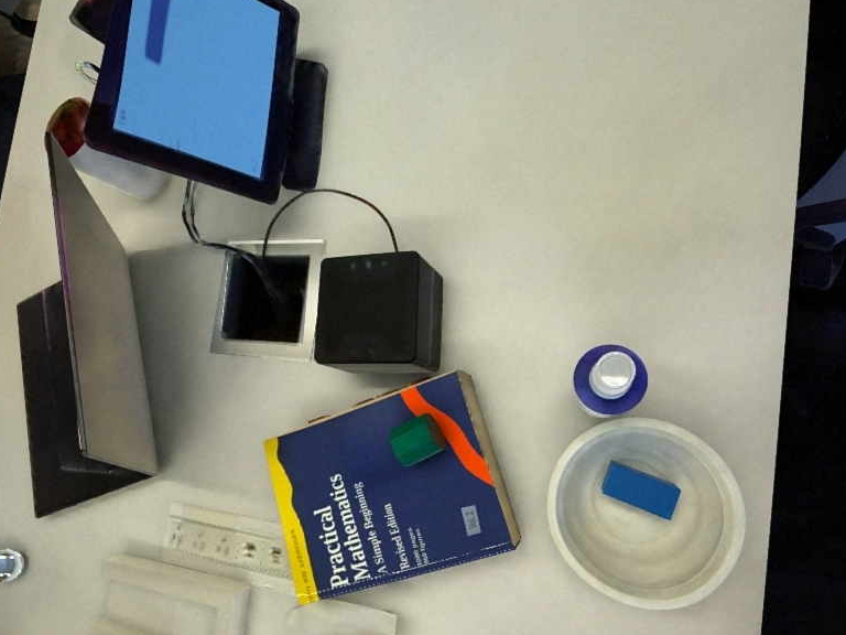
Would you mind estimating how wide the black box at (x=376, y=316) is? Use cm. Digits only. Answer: 13.6
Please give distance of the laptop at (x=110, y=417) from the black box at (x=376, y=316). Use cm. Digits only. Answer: 29.6
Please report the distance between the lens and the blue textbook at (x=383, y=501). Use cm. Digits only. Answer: 43.4
